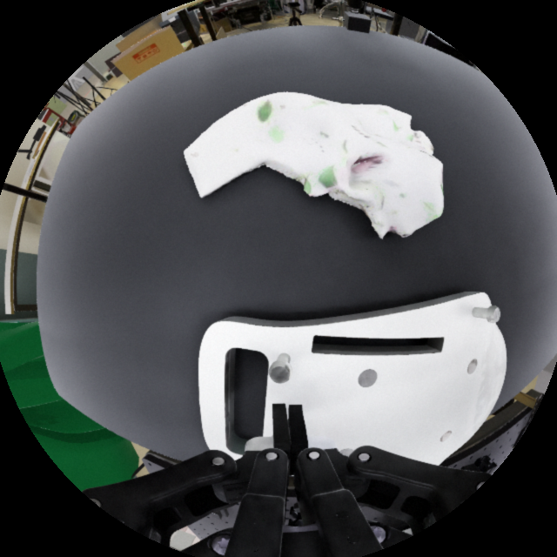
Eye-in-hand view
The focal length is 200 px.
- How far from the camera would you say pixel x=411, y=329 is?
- 10.4 cm
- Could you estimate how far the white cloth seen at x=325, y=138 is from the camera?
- 10.9 cm
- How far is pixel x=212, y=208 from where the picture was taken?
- 14.6 cm
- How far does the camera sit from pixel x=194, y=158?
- 12.9 cm
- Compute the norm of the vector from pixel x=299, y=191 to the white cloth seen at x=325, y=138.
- 4.4 cm
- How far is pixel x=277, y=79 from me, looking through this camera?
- 14.9 cm
